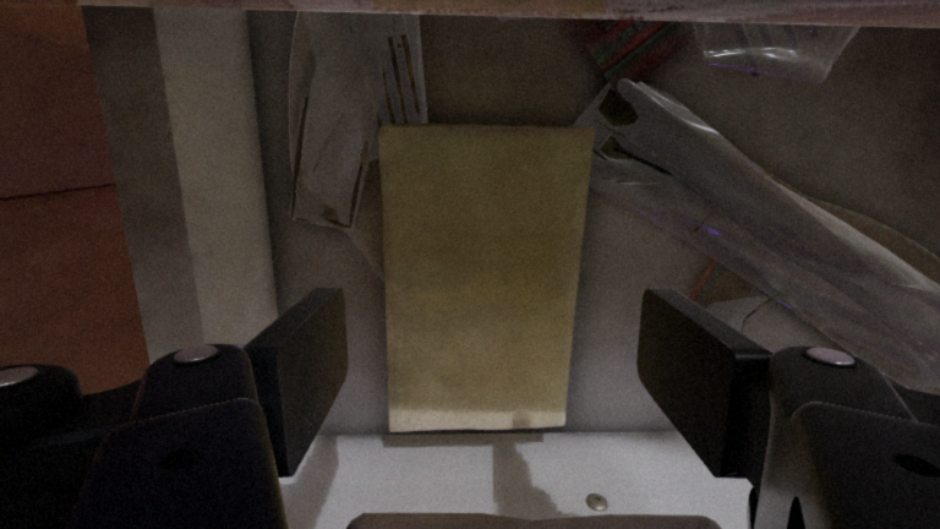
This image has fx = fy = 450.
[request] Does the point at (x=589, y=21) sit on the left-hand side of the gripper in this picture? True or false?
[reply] False
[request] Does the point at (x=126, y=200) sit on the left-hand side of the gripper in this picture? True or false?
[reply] True
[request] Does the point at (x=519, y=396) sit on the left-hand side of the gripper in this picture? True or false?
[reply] False
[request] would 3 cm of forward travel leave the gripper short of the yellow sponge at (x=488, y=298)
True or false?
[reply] True
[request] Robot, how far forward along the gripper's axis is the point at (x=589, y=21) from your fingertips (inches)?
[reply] 2.5 in
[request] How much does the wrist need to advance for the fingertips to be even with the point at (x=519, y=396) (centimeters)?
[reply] 5.2 cm
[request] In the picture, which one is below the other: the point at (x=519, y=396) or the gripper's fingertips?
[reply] The point at (x=519, y=396)
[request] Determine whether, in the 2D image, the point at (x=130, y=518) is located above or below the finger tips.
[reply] Below
